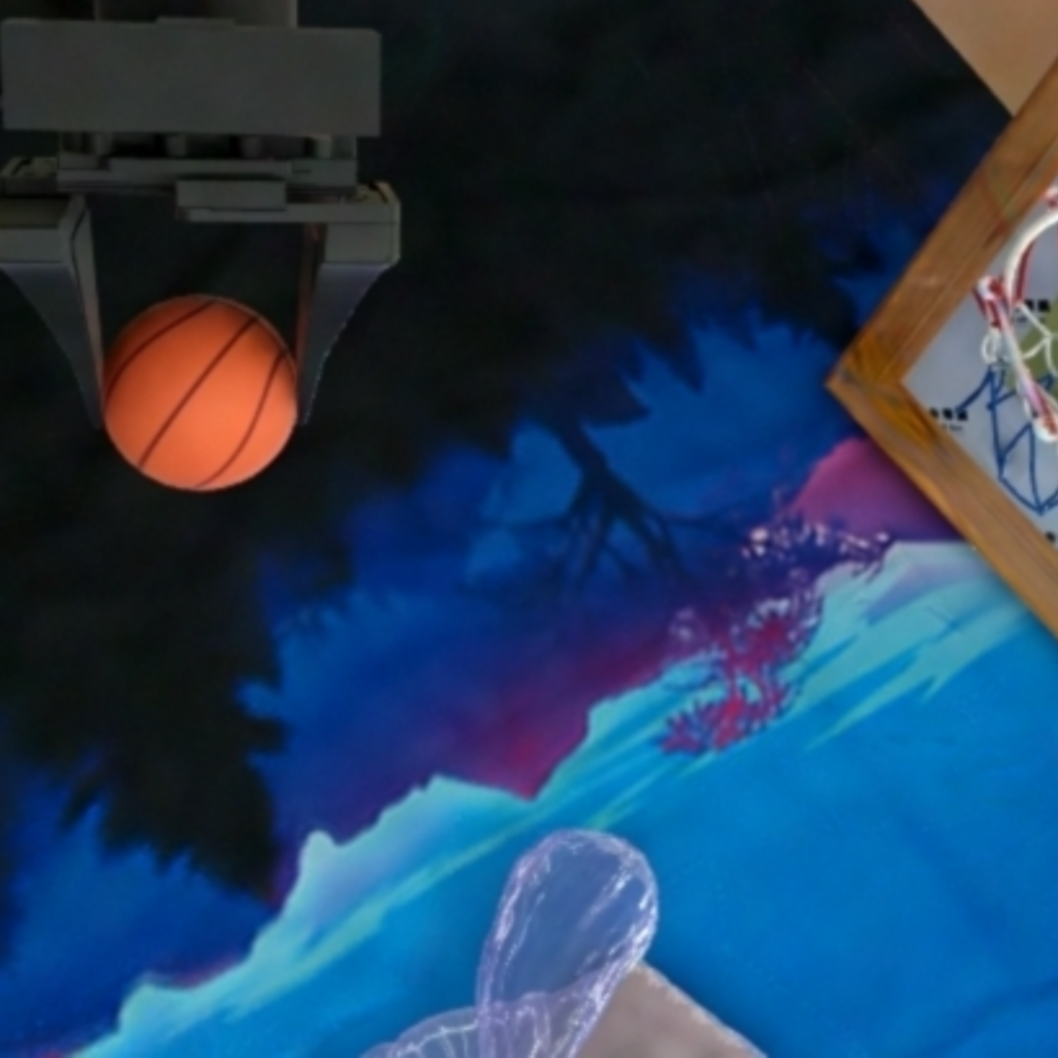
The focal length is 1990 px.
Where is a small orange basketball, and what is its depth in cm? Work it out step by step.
Location: (169, 406)
Edge pixels: (198, 294), (198, 489)
Apparent span = 489 - 294 = 195 px
Real span ~ 6.2 cm
Distance = focal length * real span / apparent span = 1990 * 6.2 / 195 = 63.3 cm
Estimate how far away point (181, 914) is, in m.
0.818
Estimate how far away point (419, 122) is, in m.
1.028
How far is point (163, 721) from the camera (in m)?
0.858
